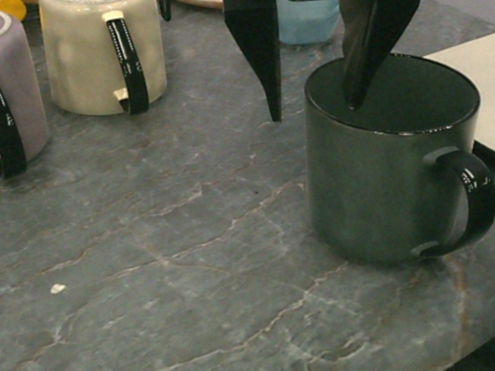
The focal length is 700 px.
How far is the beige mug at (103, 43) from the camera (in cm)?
50.7
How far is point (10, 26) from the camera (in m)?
0.446
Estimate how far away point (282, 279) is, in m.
0.368
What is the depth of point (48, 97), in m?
0.546
